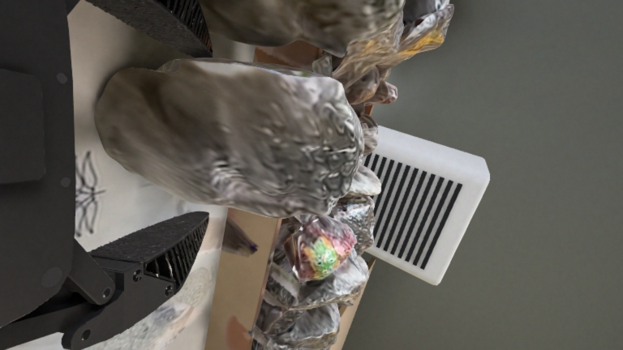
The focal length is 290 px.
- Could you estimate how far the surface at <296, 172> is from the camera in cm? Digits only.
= 16.6
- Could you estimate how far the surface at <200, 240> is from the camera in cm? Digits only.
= 16.4
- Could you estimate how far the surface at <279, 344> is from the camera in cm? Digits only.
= 36.6
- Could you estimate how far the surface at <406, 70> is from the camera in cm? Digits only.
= 194.0
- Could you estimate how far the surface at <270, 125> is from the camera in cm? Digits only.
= 15.4
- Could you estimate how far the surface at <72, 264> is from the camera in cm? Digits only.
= 8.6
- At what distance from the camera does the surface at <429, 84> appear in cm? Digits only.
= 189.5
